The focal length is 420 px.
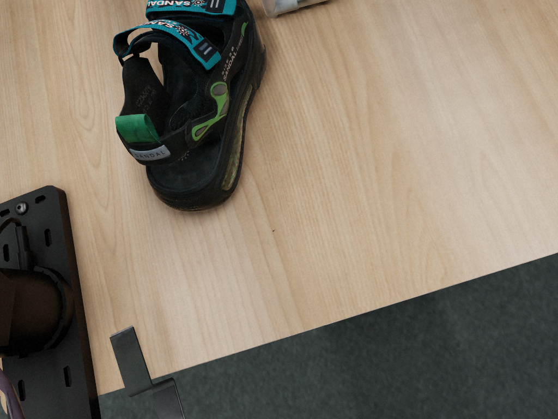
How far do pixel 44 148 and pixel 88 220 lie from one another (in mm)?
85

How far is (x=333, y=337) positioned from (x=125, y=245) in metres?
0.654

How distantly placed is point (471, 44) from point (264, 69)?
0.158 meters

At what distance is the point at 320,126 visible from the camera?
0.322 metres

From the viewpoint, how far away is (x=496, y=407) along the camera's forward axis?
0.805 m

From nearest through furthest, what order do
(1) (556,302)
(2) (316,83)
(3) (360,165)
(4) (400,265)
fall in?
1. (4) (400,265)
2. (3) (360,165)
3. (2) (316,83)
4. (1) (556,302)

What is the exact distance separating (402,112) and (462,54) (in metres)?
0.062

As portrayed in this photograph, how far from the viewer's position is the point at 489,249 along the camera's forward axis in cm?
27.8

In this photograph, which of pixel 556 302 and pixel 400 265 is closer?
pixel 400 265

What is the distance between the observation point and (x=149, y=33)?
267 mm

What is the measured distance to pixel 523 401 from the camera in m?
0.798

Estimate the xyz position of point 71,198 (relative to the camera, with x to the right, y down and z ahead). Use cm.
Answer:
(-17.8, -0.9, 35.6)

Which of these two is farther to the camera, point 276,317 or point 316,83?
point 316,83

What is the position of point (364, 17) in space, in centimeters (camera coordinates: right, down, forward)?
(6.9, -15.4, 33.4)

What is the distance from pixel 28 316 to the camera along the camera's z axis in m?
0.283

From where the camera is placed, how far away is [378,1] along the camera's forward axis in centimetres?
33.5

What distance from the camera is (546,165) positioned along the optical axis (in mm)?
282
